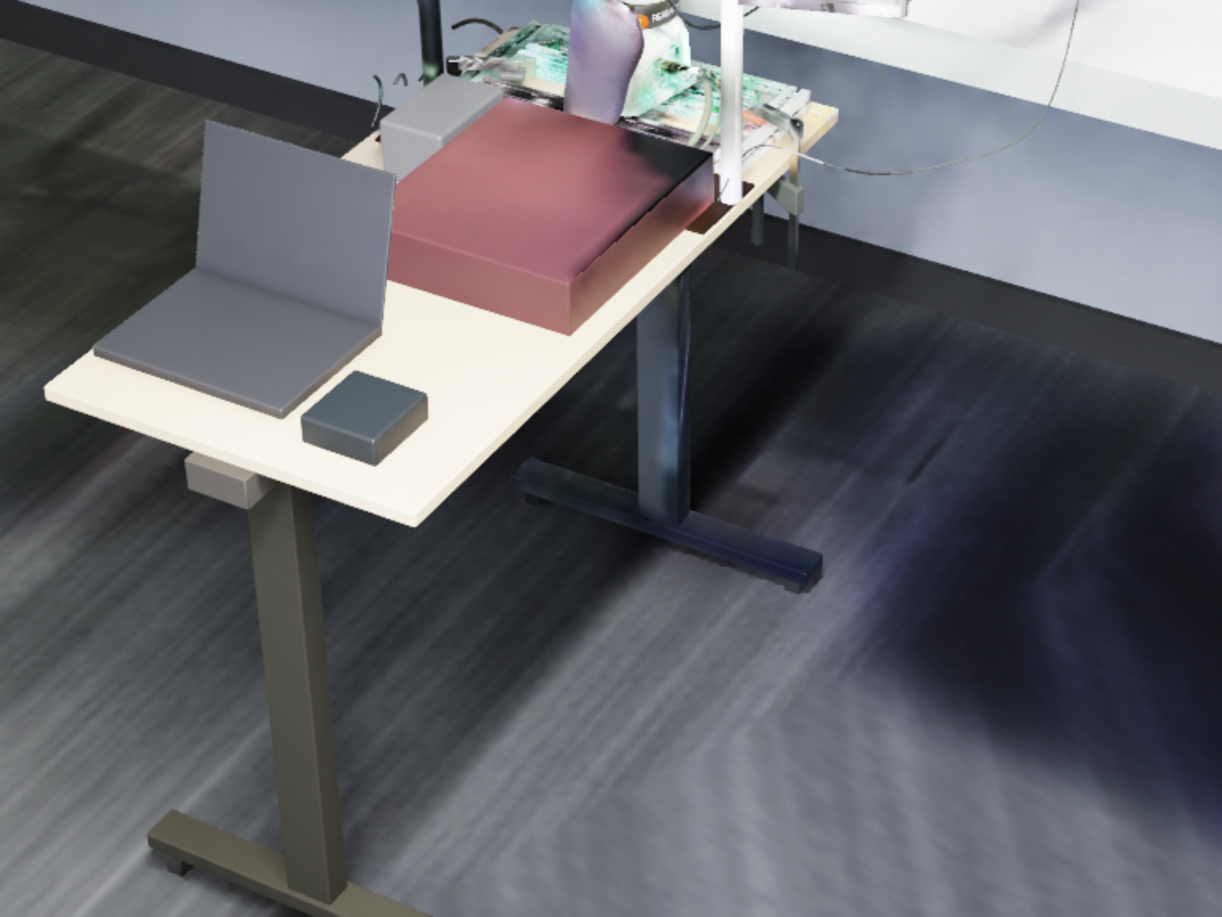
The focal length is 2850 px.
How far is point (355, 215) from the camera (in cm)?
390.9
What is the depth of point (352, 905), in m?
4.278
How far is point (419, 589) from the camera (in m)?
5.011
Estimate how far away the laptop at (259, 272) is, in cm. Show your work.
True span ≈ 37.6 cm
Edges: (217, 397), (302, 148)
Span in the image = √((302 − 217)² + (397 − 148)²) = 263 px
Distance from the camera = focal length × true span ÷ span in the image = 2850 × 37.6 ÷ 263 = 407.5 cm
